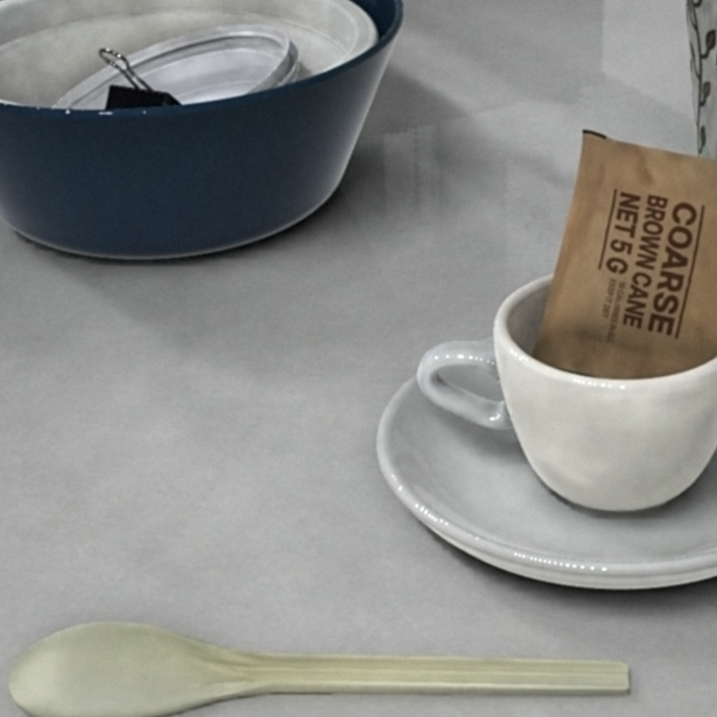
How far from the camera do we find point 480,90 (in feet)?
2.498

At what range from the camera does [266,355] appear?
0.577 meters

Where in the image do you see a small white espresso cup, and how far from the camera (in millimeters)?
(573, 420), 450 millimeters

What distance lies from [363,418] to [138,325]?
3.71 inches

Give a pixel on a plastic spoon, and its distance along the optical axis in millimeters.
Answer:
[113, 659], 435 millimeters

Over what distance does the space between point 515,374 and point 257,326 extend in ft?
0.503

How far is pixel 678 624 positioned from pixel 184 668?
0.391ft

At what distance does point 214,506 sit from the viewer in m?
0.505

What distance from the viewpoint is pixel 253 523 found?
49.8cm

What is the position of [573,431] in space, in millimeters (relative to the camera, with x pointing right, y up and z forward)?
(52, -18, 453)

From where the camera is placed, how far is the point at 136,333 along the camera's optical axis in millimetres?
592

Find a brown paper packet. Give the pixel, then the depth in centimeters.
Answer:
[664,272], 46.9 centimeters

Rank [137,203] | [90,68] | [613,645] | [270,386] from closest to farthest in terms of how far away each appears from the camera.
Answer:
[613,645]
[270,386]
[137,203]
[90,68]

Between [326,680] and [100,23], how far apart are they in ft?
1.164

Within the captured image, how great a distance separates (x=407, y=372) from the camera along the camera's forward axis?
564mm

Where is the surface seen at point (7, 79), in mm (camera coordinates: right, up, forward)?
(-128, 102, 685)

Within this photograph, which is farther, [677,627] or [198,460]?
[198,460]

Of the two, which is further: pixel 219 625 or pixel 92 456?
pixel 92 456

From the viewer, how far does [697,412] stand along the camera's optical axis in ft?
1.477

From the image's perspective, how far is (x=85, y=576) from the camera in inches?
18.90
